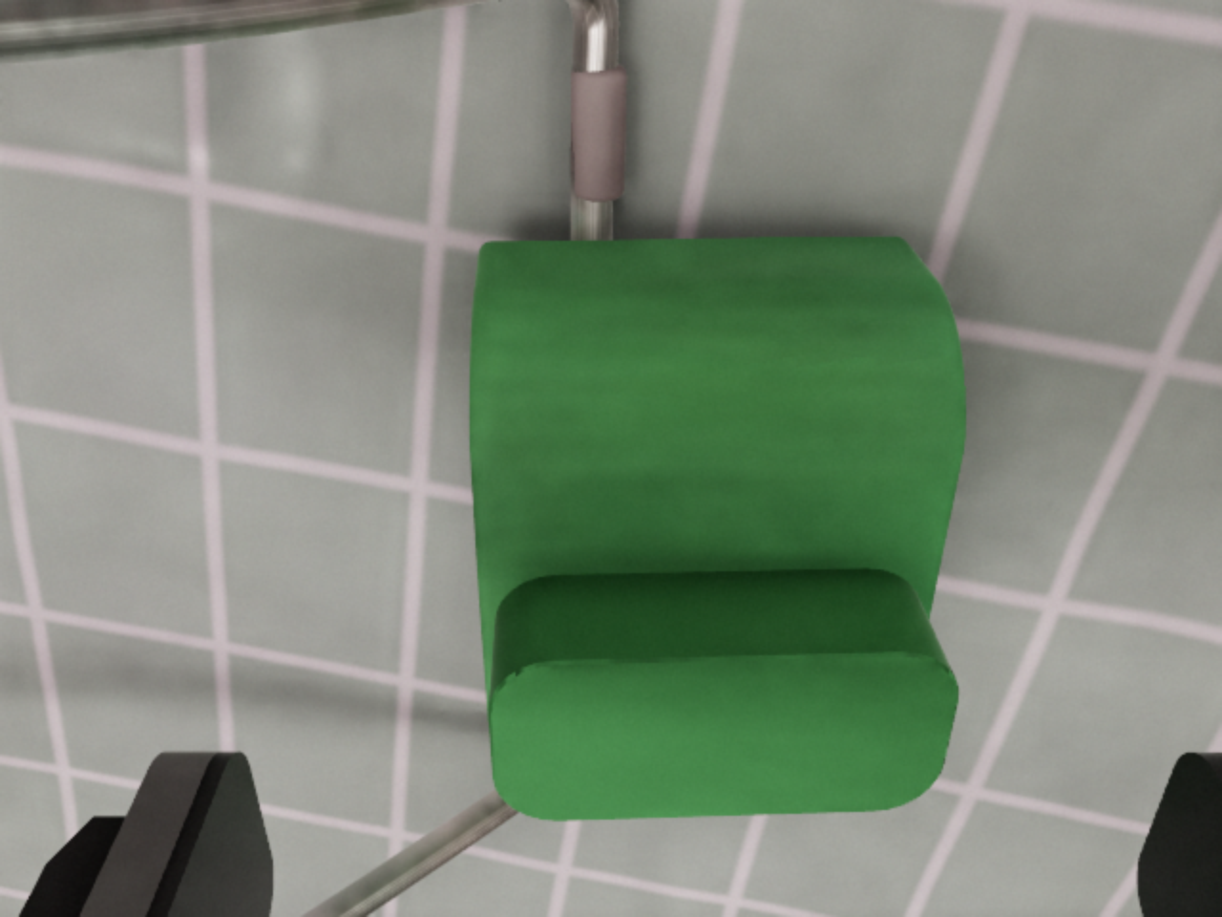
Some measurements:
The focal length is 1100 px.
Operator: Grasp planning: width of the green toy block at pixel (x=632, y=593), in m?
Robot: 0.063 metres
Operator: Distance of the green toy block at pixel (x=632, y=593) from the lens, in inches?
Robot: 5.7 inches
